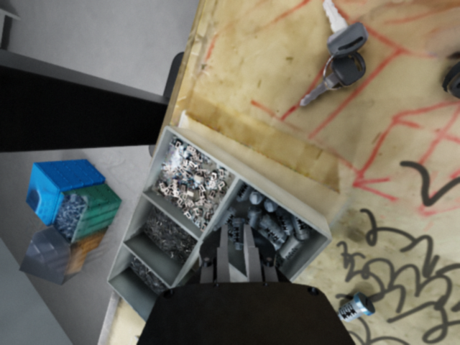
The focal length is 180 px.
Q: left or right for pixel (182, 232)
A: left
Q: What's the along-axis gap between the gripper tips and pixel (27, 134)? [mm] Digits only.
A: 180
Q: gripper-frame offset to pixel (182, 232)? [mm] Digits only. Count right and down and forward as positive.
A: [-65, 19, 42]
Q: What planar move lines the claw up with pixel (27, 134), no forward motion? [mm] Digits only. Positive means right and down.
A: [-379, -102]
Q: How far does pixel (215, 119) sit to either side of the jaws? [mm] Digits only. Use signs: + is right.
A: -21
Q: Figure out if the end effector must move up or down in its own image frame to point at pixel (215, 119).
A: up
